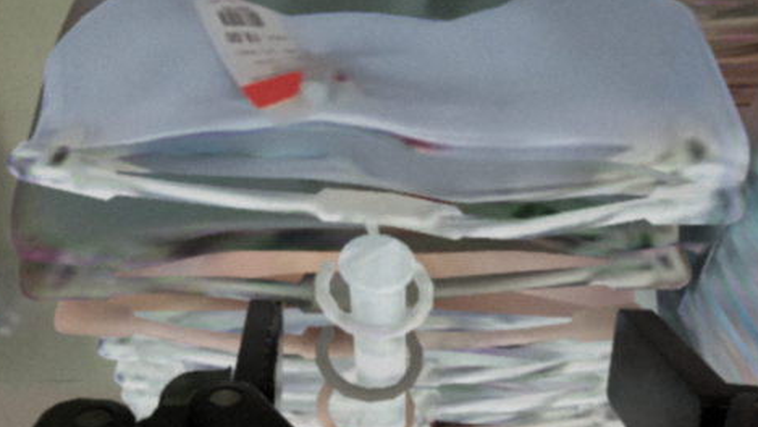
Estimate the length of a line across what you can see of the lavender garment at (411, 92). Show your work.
True size ~ 29.0 cm
Edges: (42, 107), (725, 81)
Apparent size = sqrt((725 - 42)**2 + (107 - 81)**2) = 683 px
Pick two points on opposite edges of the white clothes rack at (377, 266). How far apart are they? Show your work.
True size ~ 3.1 cm
Edges: (376, 234), (376, 325)
Apparent size = 325 - 234 = 91 px
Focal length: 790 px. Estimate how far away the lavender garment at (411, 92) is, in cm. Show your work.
Distance = focal length * true size / apparent size = 790 * 29.0 / 683 = 33.5 cm
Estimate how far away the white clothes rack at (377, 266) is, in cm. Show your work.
Distance = focal length * true size / apparent size = 790 * 3.1 / 91 = 26.9 cm
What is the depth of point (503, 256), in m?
0.398
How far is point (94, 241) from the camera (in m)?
0.351
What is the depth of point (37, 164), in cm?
31.0
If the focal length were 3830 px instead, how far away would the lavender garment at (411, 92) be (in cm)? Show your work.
Distance = focal length * true size / apparent size = 3830 * 29.0 / 683 = 162.6 cm
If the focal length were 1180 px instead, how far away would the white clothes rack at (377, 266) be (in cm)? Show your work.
Distance = focal length * true size / apparent size = 1180 * 3.1 / 91 = 40.2 cm
